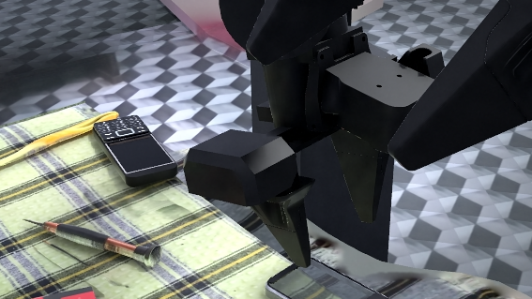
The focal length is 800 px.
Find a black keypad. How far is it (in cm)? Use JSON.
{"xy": [129, 124], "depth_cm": 79.8}
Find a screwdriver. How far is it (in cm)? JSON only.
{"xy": [152, 253], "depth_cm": 61.3}
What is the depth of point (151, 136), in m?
0.781
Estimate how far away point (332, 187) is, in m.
1.026
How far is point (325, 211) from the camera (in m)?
1.037
